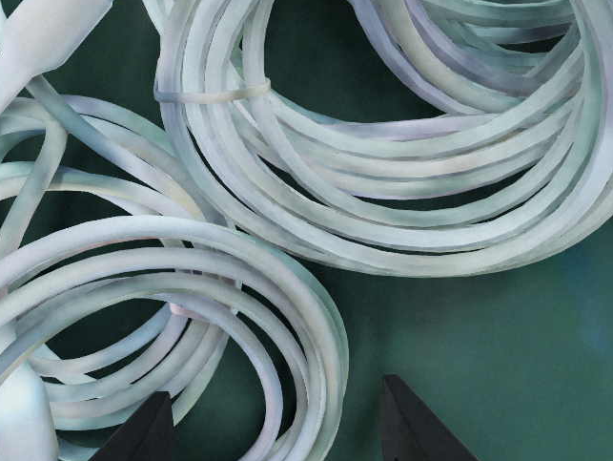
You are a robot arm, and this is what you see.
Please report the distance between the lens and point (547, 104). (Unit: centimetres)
Around 9.1cm.
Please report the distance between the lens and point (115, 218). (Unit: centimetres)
Around 8.7cm.
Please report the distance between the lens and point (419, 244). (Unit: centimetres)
Around 10.1cm.
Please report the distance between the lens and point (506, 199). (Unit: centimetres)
Around 9.7cm.
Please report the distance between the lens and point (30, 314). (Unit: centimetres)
Around 9.4cm.
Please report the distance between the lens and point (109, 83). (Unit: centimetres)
Around 12.2cm.
